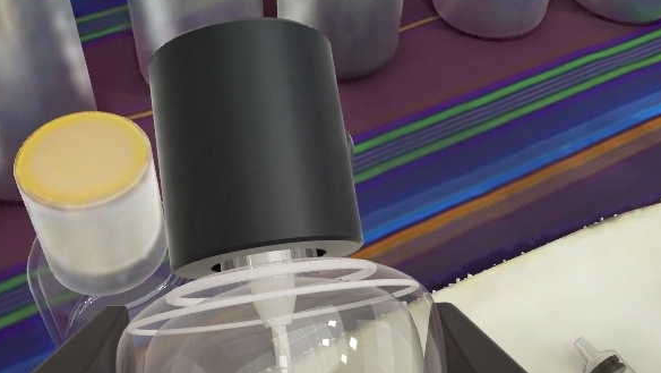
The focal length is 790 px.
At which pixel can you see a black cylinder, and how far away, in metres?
(263,75), 0.106 metres

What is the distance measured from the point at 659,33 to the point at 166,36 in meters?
0.224

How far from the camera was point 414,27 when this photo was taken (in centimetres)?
36.1

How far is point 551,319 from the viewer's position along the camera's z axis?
0.253 m

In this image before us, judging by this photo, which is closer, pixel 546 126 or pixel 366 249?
pixel 366 249

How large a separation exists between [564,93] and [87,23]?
21.2 cm

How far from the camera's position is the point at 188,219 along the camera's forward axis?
0.104 metres

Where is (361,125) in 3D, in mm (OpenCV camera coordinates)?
(13, -25, 319)

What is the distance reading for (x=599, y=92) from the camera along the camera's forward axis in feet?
1.105

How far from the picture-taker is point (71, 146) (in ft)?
0.631

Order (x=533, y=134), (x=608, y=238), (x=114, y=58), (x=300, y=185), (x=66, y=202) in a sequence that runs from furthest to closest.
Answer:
(x=114, y=58)
(x=533, y=134)
(x=608, y=238)
(x=66, y=202)
(x=300, y=185)

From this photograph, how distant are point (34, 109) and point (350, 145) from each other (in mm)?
111

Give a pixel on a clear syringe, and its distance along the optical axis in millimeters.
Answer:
(609, 365), 229 millimeters

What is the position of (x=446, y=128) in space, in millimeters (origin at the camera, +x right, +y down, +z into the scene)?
(47, -23, 319)

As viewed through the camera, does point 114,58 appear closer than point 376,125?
No

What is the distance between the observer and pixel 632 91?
0.338 m

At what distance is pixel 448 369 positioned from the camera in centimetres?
10.2

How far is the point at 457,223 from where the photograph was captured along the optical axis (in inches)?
11.31
